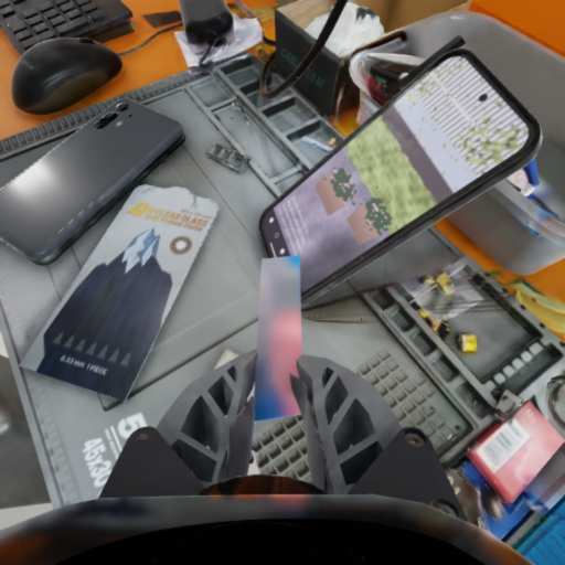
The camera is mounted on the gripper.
Relative to the camera, the screen protector package at [171, 236] sits at a depth of 0.27 meters.
The Euclidean distance from the red small box at [519, 459] to the dark grey rounded slab at [71, 199] measures 0.34 meters.
Looking at the spot at pixel [235, 432] and the small elongated container at [283, 338], the one further back is the small elongated container at [283, 338].
The camera depth at the dark grey rounded slab at [71, 199] is 0.27 meters.
The phone at [354, 185] sits 0.22 meters from the camera.
